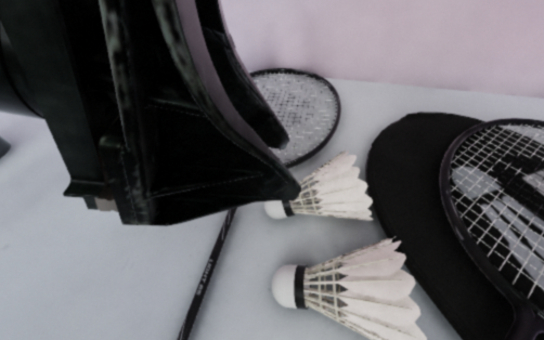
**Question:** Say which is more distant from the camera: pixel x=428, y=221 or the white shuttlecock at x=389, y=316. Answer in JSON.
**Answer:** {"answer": "pixel x=428, y=221"}

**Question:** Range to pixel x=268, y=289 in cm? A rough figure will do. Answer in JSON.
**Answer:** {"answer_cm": 17}

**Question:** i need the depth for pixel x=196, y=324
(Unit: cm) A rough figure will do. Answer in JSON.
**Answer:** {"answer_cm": 16}

